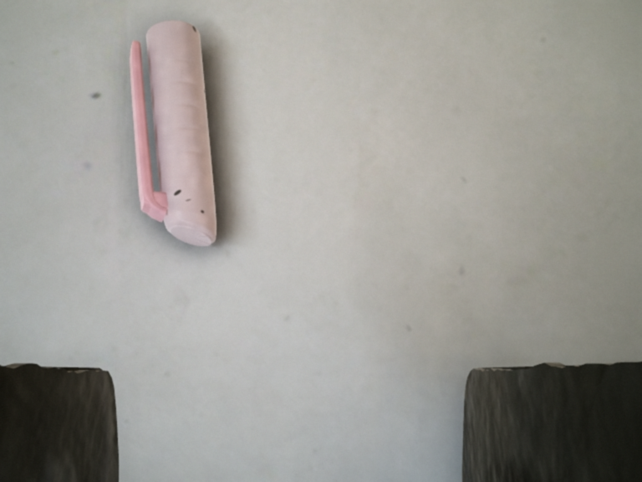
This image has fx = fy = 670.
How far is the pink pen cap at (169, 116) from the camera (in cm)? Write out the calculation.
True span ≈ 5.5 cm
Edges: (161, 21), (180, 240)
Span in pixels = √((180 − 161)² + (240 − 21)²) = 220 px
Depth = focal length × true span ÷ span in pixels = 670 × 5.5 ÷ 220 = 16.8 cm
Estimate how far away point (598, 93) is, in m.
0.177
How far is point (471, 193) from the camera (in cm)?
16.8
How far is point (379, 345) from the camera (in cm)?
15.6
